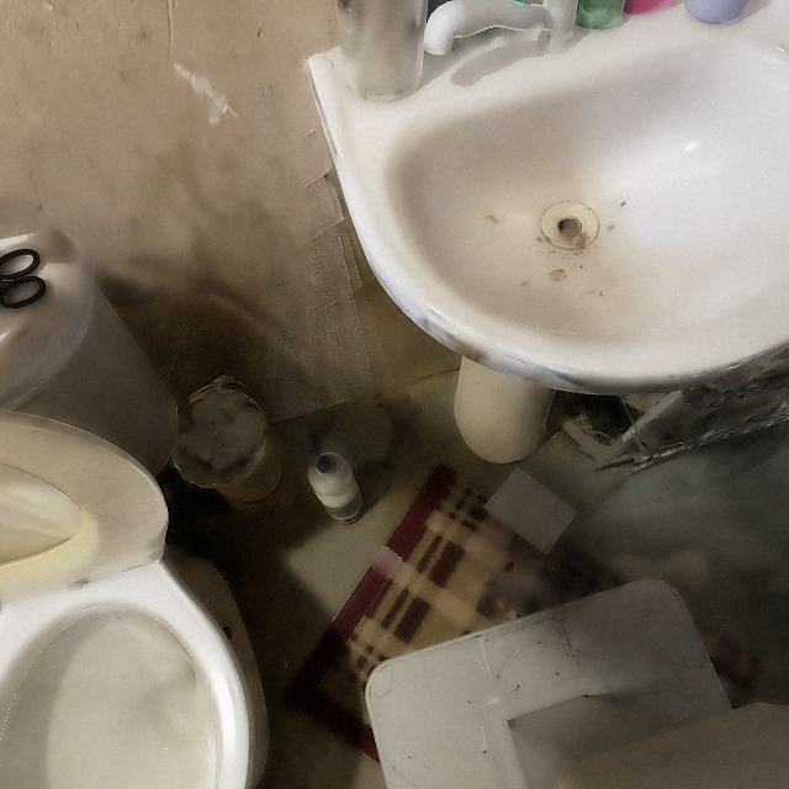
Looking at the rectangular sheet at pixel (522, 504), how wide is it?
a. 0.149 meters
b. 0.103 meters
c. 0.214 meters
a.

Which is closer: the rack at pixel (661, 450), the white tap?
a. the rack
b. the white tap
b.

